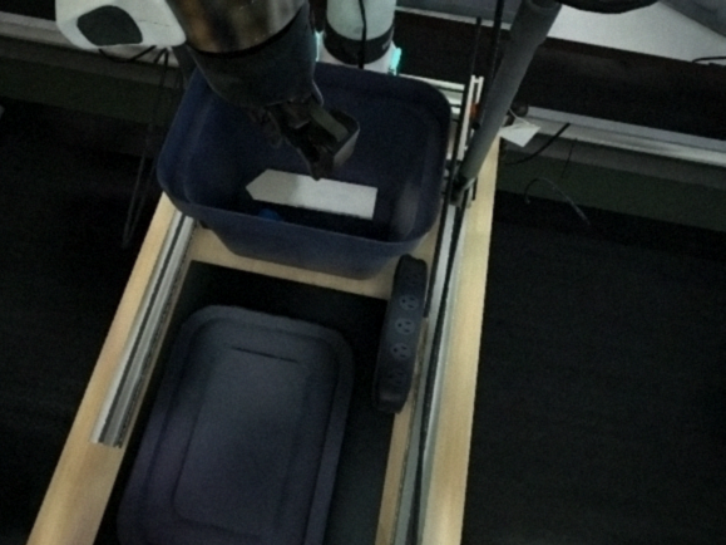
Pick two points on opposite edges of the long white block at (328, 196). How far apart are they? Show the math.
Actual size ≈ 22.9 cm
Edge pixels: (250, 182), (374, 204)
Apparent size = √((374 − 250)² + (204 − 182)²) = 126 px
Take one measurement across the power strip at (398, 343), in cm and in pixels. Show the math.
Actual size ≈ 25.1 cm
Edge pixels: (387, 412), (413, 256)
Apparent size = √((413 − 387)² + (412 − 256)²) = 158 px
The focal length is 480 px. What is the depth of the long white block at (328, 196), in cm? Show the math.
Distance from the camera = focal length × actual size ÷ apparent size = 480 × 22.9 ÷ 126 = 87.2 cm
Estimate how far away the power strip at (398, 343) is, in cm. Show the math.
Distance from the camera = focal length × actual size ÷ apparent size = 480 × 25.1 ÷ 158 = 76.3 cm
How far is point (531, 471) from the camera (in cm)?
143.1
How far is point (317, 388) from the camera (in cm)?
73.6
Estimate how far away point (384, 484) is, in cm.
70.3
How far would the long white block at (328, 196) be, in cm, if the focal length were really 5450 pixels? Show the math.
Distance from the camera = focal length × actual size ÷ apparent size = 5450 × 22.9 ÷ 126 = 990.5 cm
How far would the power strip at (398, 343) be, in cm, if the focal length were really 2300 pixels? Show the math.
Distance from the camera = focal length × actual size ÷ apparent size = 2300 × 25.1 ÷ 158 = 365.4 cm
